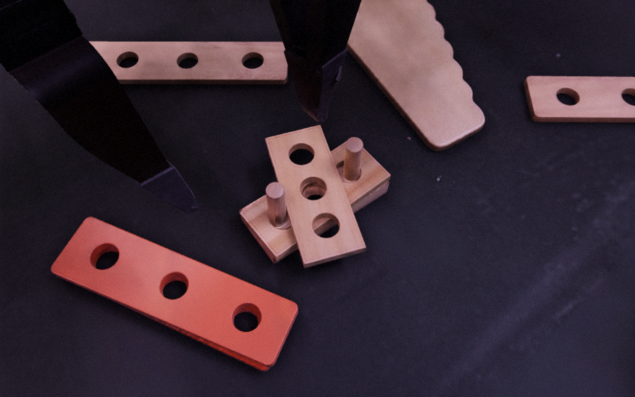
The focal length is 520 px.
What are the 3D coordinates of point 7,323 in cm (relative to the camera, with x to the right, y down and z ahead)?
(-13.9, 5.6, 23.4)

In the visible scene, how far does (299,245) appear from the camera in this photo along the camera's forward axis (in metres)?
0.23

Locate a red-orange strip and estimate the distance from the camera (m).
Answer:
(204, 311), 0.225 m

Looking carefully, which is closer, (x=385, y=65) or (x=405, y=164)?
(x=405, y=164)

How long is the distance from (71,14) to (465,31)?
254 millimetres

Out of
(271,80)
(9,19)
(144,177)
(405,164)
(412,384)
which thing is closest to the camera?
(9,19)

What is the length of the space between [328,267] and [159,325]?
0.08m

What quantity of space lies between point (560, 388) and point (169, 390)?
16.6 centimetres

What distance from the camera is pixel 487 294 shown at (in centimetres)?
24.2

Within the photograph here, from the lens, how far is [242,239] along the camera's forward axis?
254 millimetres

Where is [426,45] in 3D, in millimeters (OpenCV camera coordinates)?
(64, -89, 305)

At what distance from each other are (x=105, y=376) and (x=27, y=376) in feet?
0.11

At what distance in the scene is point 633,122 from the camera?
0.29 meters

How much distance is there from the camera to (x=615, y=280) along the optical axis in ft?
0.81

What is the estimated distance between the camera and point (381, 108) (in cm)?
29.2

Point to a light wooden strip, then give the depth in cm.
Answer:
[162, 63], 30.0 cm

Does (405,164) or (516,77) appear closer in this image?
(405,164)

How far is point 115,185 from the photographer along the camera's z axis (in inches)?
10.54

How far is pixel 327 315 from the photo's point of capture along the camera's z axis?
23.6cm
